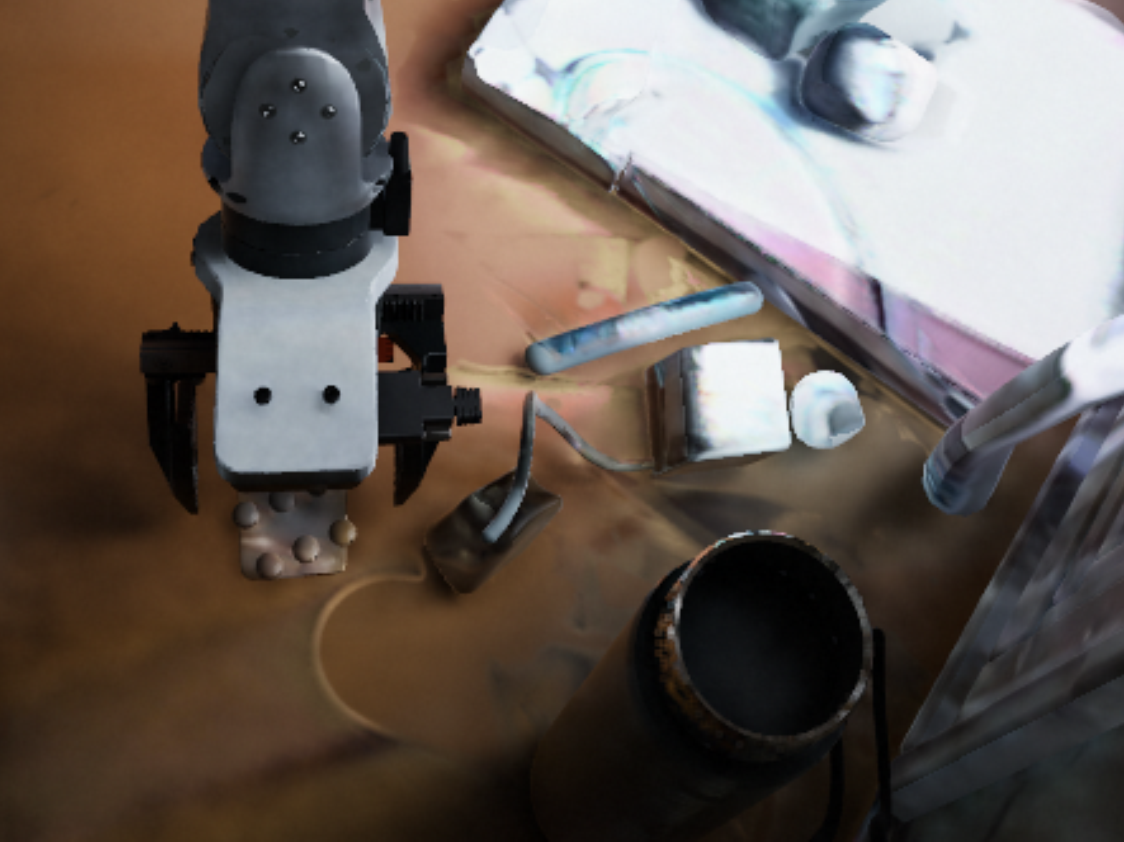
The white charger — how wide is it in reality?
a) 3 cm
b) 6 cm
b
